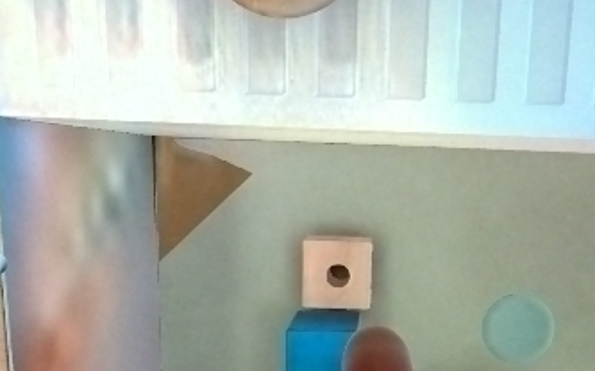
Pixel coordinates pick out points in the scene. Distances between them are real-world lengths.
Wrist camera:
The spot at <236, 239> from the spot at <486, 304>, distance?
Approx. 11.9 cm
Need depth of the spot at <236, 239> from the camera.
Approx. 23.4 cm
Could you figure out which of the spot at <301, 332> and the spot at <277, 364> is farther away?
The spot at <277, 364>
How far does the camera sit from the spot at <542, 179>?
Approx. 20.8 cm
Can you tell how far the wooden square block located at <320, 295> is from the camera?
Approx. 21.2 cm
